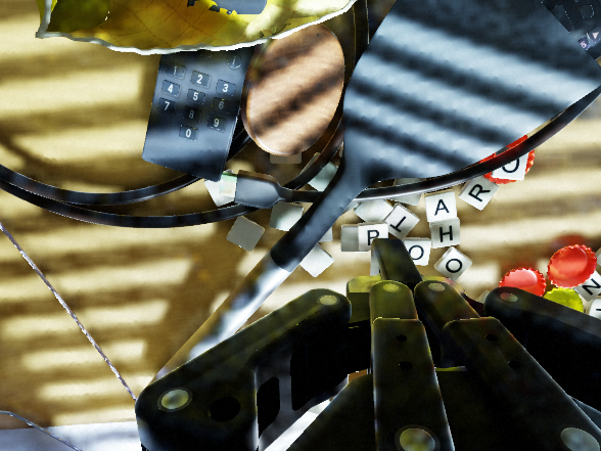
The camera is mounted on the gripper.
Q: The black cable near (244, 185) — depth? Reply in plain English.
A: I'd say 258 mm.
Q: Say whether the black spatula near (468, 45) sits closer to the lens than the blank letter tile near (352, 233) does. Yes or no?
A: yes
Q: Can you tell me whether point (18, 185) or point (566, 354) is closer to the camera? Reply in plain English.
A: The closer one is point (566, 354).
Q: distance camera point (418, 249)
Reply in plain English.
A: It's about 293 mm away.
